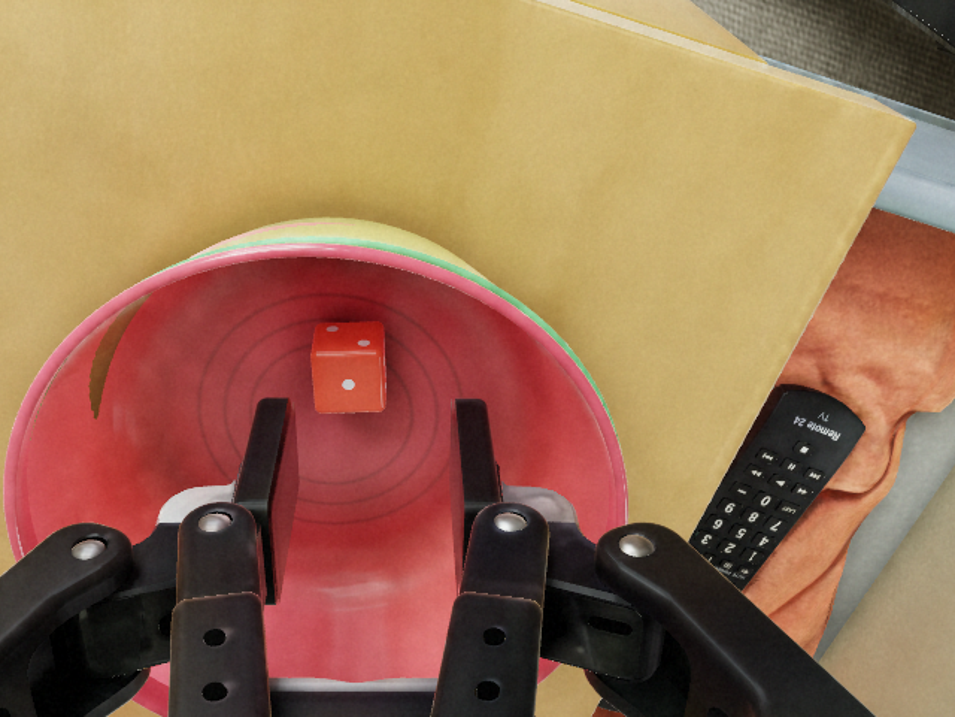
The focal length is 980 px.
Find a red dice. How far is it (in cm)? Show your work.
Location: (358, 386)
Endpoints: (346, 322), (349, 412)
Size in pixels = sqrt((349 - 346)^2 + (412 - 322)^2) = 90 px
True size: about 2.0 cm
Depth = focal length * true size / size in pixels = 980 * 2.0 / 90 = 21.8 cm
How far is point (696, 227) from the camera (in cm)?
21.4
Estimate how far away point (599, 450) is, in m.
0.193
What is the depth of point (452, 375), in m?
0.225
